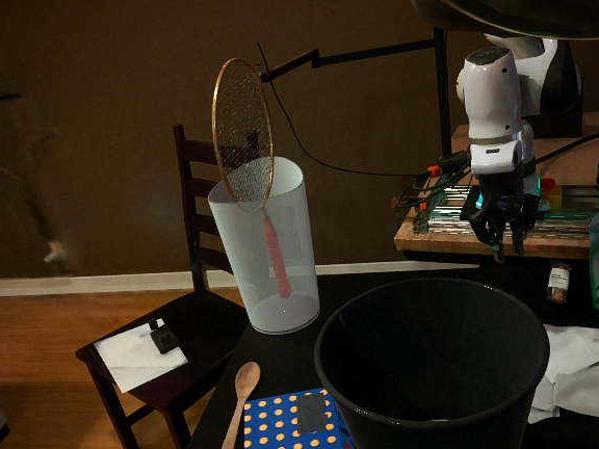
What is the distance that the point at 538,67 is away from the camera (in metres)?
0.885

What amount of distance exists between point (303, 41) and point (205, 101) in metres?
0.533

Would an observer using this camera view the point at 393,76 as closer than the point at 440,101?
No

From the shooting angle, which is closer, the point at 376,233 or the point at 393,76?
the point at 393,76

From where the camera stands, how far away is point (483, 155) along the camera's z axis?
2.815 feet

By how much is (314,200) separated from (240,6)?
0.906 m

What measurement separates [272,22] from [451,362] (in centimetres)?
188.1

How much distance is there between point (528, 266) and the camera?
1260mm

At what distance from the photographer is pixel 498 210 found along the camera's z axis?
925 mm

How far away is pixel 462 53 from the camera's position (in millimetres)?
2222

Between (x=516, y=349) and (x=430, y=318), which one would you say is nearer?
(x=516, y=349)

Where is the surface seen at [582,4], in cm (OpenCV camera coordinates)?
(4.8, -3.7, 9.2)

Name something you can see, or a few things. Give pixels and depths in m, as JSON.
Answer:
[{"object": "racket", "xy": [213, 128], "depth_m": 0.959}, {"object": "white napkin", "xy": [574, 342], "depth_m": 0.936}, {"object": "dark wooden chair", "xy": [198, 319], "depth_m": 1.890}, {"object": "black bin", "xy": [453, 346], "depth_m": 0.798}, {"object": "wooden spoon", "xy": [251, 372], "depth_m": 1.095}, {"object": "white cloth", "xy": [576, 392], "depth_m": 0.854}]

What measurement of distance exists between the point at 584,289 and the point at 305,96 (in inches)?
62.39

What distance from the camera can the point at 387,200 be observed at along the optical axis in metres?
2.577

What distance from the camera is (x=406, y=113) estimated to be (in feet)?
7.810

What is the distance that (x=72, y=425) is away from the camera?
2.217 meters

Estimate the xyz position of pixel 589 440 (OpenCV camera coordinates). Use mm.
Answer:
(433, 323, 811)
